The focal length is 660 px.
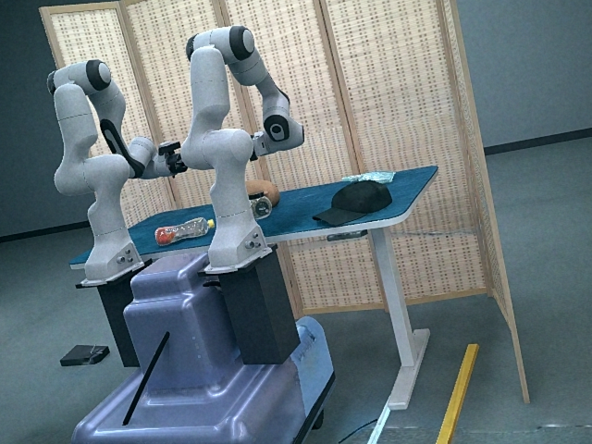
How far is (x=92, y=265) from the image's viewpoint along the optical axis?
2.139 metres

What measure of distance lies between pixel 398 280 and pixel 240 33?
3.682 ft

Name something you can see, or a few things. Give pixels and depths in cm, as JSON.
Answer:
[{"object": "black baseball cap", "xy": [346, 200], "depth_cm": 216.0}, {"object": "flat black box", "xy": [80, 354], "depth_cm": 359.9}, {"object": "plastic bottle", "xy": [185, 228], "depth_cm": 244.7}]

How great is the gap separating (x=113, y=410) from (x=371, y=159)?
160.8 cm

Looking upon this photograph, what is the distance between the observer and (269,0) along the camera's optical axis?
2979mm

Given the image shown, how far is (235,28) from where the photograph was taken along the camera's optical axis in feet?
6.370

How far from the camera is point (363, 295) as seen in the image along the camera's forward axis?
10.653ft

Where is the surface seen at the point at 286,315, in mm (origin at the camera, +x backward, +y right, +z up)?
(-2066, -31, -295)

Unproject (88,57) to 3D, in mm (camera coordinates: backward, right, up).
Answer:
(-3010, -952, 752)

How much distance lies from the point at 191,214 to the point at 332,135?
2.449 feet

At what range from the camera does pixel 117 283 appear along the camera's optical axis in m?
2.106

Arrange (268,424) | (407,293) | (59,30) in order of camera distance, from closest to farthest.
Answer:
(268,424) → (59,30) → (407,293)

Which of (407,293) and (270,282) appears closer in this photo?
(270,282)

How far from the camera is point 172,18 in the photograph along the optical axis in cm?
314.5

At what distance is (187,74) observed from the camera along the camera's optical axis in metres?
3.202

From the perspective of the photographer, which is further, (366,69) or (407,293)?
(407,293)

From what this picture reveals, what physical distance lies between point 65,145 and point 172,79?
1.190 m

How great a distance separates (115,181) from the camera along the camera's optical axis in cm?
213.4
